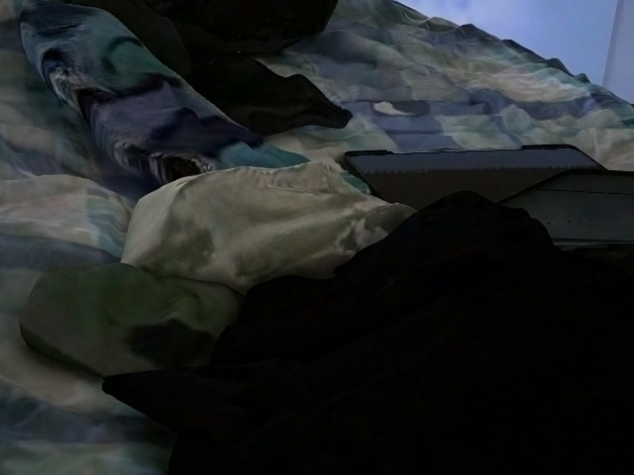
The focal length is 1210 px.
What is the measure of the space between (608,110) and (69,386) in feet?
3.130

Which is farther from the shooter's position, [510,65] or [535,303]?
[510,65]

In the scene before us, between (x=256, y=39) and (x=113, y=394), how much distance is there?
0.982 m

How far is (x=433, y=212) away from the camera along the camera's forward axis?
2.768 ft

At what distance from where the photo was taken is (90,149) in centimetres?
114.2

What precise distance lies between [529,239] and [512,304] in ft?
0.458

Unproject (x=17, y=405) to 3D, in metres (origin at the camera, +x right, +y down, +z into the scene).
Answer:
(-0.168, 0.094, 0.683)

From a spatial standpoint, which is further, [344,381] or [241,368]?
[241,368]

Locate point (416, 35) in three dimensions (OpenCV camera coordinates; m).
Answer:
(0.147, -0.299, 1.789)

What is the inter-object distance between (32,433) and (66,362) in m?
0.093

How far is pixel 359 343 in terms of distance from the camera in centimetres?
69.8

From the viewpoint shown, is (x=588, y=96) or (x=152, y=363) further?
(x=588, y=96)

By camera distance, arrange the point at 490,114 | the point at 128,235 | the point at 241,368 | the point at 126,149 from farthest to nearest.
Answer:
the point at 490,114, the point at 126,149, the point at 128,235, the point at 241,368

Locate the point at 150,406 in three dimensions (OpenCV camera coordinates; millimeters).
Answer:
(-91, 92, 661)

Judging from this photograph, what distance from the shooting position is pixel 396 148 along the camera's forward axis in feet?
4.394

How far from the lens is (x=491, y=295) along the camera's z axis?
2.215 ft

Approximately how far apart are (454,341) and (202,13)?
990mm

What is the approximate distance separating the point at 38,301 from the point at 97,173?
36.7 cm

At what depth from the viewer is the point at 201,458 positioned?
0.634 m

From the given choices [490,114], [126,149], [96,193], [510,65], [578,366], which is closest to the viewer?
[578,366]

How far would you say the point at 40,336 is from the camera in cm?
74.6

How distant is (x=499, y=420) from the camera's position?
63.1cm

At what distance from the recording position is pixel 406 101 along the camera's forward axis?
1.513 m
